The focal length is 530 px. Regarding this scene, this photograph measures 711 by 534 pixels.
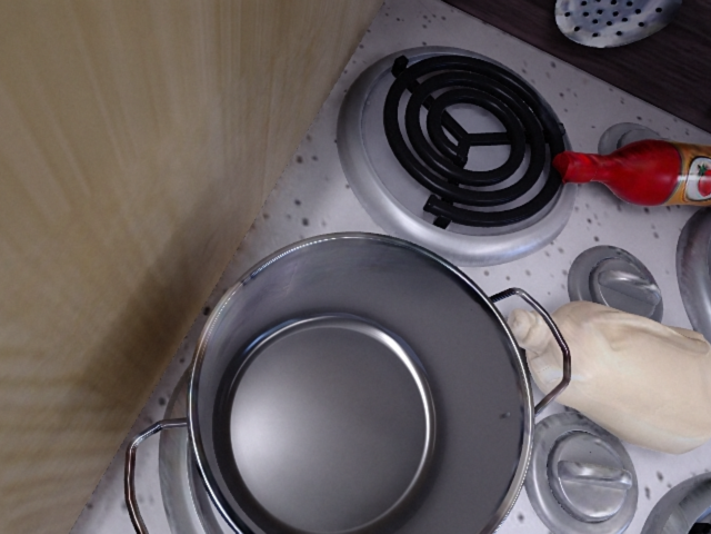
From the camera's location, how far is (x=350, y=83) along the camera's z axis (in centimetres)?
29.4

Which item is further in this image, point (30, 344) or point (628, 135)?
point (628, 135)

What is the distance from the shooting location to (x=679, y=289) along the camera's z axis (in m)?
0.285

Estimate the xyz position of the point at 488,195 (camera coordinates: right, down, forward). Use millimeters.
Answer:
(65, -35, 260)

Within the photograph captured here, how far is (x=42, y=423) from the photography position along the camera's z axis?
12.3cm

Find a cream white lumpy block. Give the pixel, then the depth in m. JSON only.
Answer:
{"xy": [666, 381], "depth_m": 0.218}

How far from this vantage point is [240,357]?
20.0 cm

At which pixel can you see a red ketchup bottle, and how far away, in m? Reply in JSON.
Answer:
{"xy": [683, 178], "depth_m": 0.269}

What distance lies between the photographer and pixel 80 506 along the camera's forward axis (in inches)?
7.35

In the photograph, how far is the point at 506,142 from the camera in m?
0.290

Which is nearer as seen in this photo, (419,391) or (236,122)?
(236,122)

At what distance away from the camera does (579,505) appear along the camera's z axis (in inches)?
8.55

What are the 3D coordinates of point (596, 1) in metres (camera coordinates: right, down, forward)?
(0.132, -0.146, 0.291)

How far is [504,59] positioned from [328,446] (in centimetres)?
25.6

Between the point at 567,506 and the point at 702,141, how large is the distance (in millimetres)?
252

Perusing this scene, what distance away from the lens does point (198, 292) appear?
8.21 inches

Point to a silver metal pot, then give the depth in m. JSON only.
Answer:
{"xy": [442, 409], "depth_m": 0.207}

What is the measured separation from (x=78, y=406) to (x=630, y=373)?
200 mm

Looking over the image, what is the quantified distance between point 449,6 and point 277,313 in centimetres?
24.5

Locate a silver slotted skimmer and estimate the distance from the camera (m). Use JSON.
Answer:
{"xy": [669, 10], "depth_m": 0.277}

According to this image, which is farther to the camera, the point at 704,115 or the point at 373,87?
the point at 704,115
